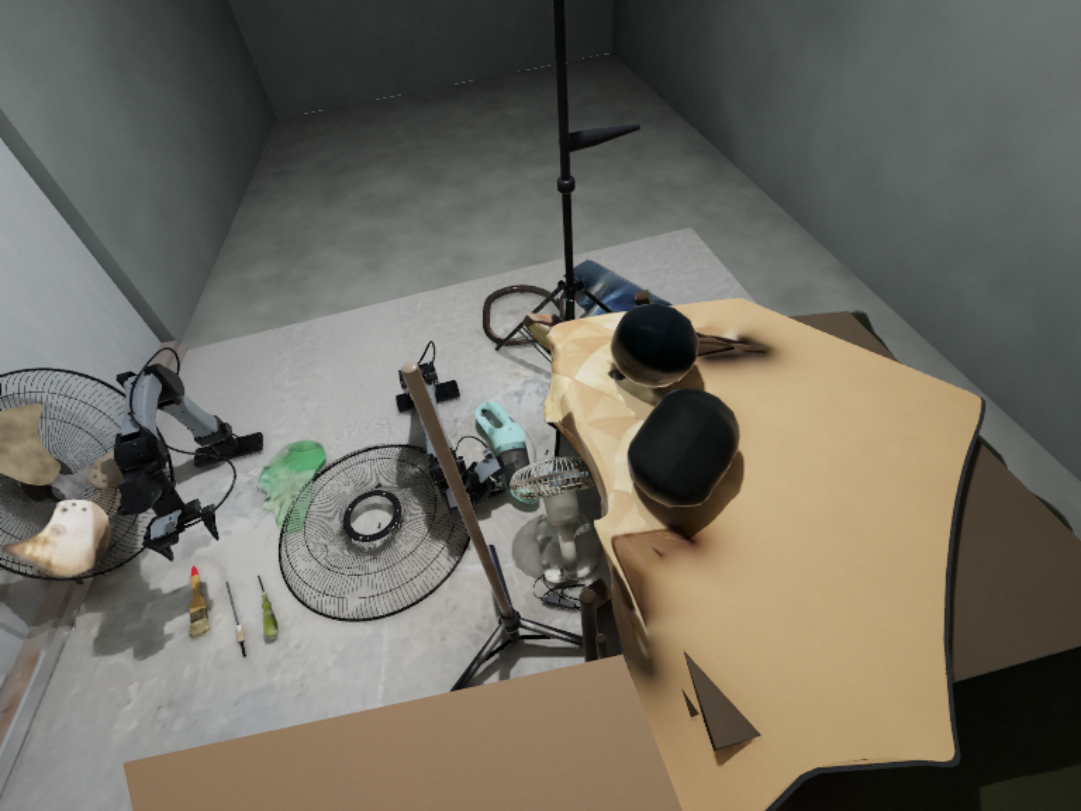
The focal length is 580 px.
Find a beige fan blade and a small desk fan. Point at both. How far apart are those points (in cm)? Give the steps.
Beige fan blade: pixel (55, 554), depth ~ 138.1 cm
Small desk fan: pixel (569, 549), depth ~ 137.6 cm
Gap across the image ~ 122.0 cm
Depth gap = 138.1 - 137.6 = 0.5 cm
Total distance = sqrt(gap across the image**2 + depth gap**2) = sqrt(122.0**2 + 0.5**2) = 122.0 cm
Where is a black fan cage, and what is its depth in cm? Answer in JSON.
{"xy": [346, 528], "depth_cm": 152.7}
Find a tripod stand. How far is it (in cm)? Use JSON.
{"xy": [503, 597], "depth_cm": 117.9}
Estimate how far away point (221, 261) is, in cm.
246.4
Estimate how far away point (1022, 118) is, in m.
1.420
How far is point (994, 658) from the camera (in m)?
0.884
